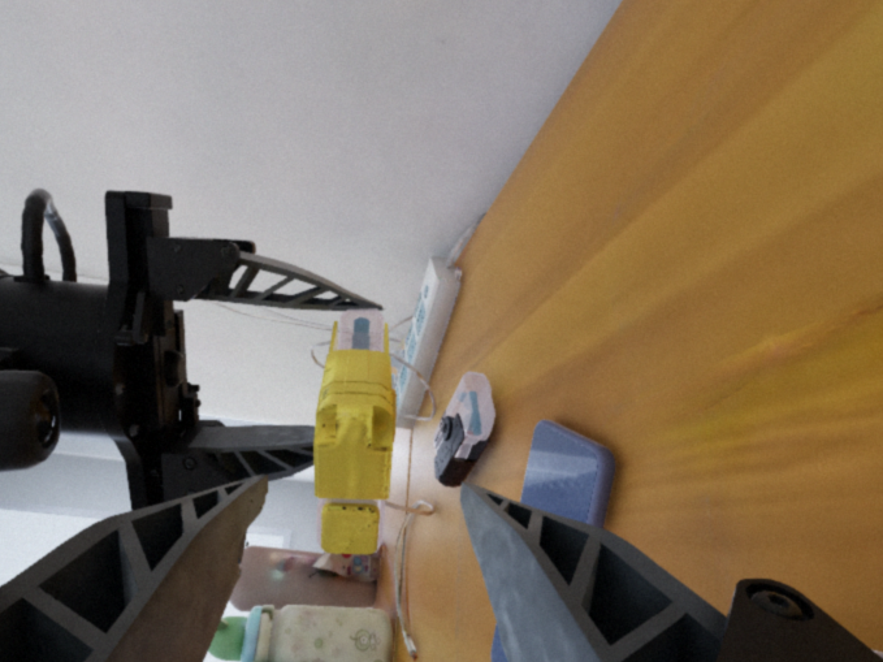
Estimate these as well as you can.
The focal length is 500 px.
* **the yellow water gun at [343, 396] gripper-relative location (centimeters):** left: 0.7; up: 1.2; forward: 3.2
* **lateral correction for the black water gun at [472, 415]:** right
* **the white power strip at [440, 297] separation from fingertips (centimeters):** 43.8
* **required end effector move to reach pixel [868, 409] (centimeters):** right: 13.6; up: 1.2; forward: 1.9
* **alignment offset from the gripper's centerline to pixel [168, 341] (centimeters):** left: 8.5; up: 1.5
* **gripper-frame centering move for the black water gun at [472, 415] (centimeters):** right: 7.4; down: 6.8
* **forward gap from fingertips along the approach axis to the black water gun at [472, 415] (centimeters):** 24.2
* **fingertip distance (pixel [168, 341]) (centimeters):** 13.4
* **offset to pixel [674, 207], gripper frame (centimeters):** right: 13.6; up: 7.2; forward: 12.3
